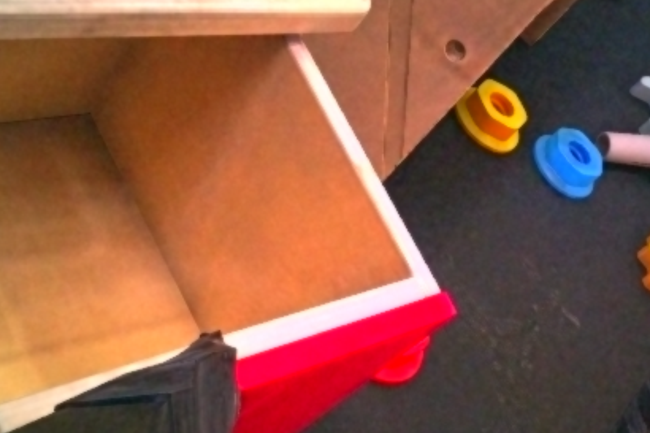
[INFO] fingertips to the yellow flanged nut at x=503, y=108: 0.322 meters
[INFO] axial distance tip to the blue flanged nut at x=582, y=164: 0.295 meters
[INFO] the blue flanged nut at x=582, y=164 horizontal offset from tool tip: right: 0.072 meters
